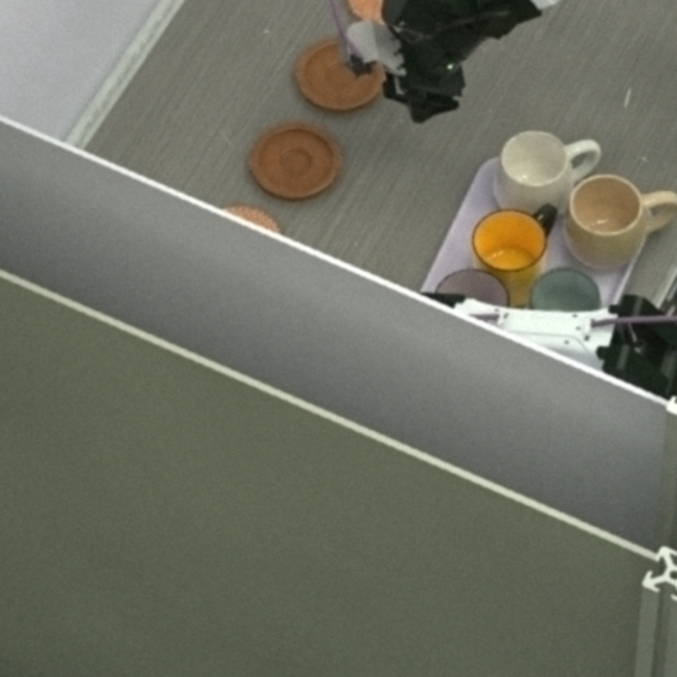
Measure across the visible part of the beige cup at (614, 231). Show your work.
Real size ≈ 10.3 cm
Edges: (605, 267), (629, 182)
Size in the image = √((629 - 605)² + (267 - 182)²) = 88 px
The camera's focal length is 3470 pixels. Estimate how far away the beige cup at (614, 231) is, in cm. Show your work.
Depth = focal length · real size / size in the image = 3470 · 10.3 / 88 = 406.1 cm
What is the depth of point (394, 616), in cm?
315.8
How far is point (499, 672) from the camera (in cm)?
313.8
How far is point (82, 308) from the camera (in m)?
3.001
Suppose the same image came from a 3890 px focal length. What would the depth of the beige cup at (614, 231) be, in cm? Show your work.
Depth = focal length · real size / size in the image = 3890 · 10.3 / 88 = 455.3 cm
